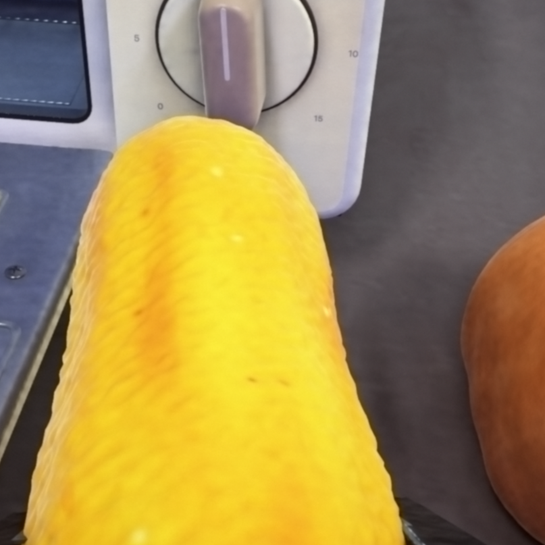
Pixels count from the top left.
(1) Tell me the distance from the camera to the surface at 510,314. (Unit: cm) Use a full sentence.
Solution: The camera depth at the surface at 510,314 is 21.7 centimeters.
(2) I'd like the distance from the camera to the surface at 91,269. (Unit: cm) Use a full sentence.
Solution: The camera is separated from the surface at 91,269 by 15.1 centimeters.
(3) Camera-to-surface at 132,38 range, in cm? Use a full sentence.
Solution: The estimated depth of the surface at 132,38 from the camera is 22.9 centimeters.
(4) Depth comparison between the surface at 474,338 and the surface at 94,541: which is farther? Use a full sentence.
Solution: Out of the surface at 474,338 and the surface at 94,541, the one further from the camera is the surface at 474,338.
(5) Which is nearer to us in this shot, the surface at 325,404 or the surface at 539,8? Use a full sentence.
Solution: Of the surface at 325,404 and the surface at 539,8, the one in front from the camera's view is the surface at 325,404.
